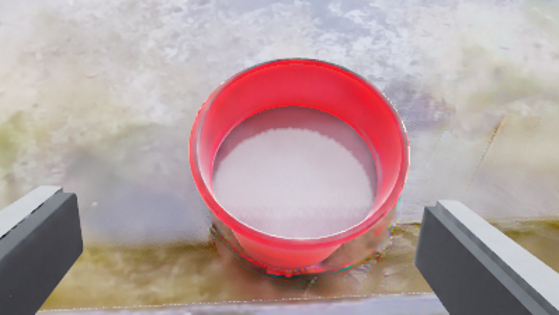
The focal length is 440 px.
Give me the width of the red bucket @ column 256, row 162, please.
Answer: 307 millimetres
